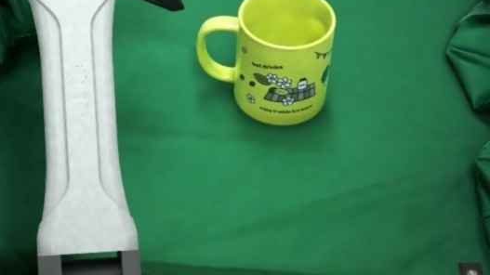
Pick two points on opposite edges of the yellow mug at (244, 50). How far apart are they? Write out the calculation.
Actual size ≈ 12.2 cm
Edges: (196, 44), (330, 62)
Apparent size = √((330 − 196)² + (62 − 44)²) = 135 px
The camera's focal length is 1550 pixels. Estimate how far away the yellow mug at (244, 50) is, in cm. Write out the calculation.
Distance = focal length × actual size / apparent size = 1550 × 12.2 / 135 = 140.1 cm
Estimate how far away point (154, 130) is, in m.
1.40
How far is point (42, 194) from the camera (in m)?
1.33
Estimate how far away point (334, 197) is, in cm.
133.4
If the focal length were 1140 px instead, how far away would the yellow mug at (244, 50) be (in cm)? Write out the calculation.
Distance = focal length × actual size / apparent size = 1140 × 12.2 / 135 = 103.0 cm
